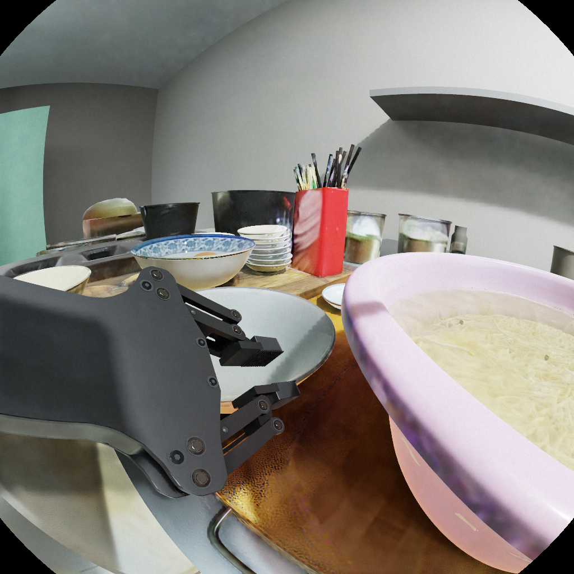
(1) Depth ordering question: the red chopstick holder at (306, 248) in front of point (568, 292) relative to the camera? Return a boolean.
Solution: False
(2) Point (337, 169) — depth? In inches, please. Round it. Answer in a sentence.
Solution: Point (337, 169) has a depth from the camera of 18 in.
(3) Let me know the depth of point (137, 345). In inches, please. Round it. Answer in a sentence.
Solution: Point (137, 345) sits 3 in from the camera.
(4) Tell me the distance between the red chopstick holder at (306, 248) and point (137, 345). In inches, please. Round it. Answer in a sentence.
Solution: Point (137, 345) lies at a distance from the red chopstick holder at (306, 248) of about 17 in.
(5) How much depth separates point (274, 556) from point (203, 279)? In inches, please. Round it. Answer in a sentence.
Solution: The additional distance from the camera to point (203, 279), beyond point (274, 556), is 9 in.
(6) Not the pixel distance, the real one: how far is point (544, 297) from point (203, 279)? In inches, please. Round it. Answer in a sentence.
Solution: Point (544, 297) and point (203, 279) sit about 17 in from each other.
